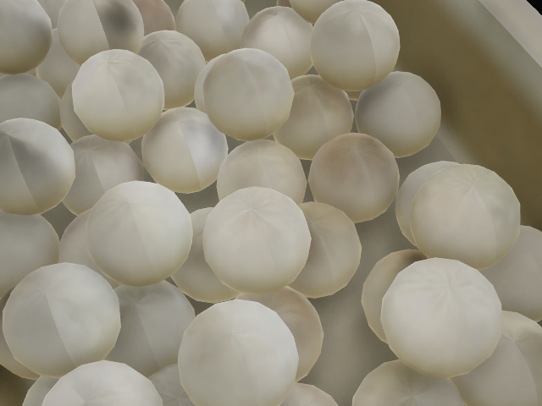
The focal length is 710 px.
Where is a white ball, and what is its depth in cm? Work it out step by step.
Position in the image: (457, 210)
Opposite edges: (411, 202), (519, 227)
Span in pixels = √((519 − 411)² + (227 − 202)²) = 111 px
True span ≈ 3.8 cm
Depth = focal length × true span / span in pixels = 710 × 3.8 / 111 = 24.3 cm
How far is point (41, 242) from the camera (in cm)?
28.6
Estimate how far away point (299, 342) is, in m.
0.25
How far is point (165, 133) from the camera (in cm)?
30.3
